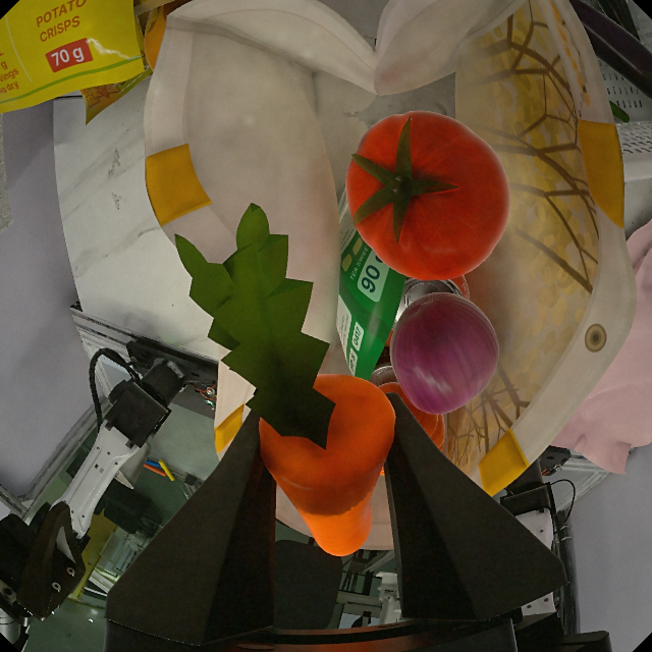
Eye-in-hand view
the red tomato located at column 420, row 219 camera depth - 108 millimetres.
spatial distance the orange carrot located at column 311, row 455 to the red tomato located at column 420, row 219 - 90 millimetres.
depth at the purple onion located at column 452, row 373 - 142 millimetres.
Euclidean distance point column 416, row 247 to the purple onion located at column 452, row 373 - 67 millimetres.
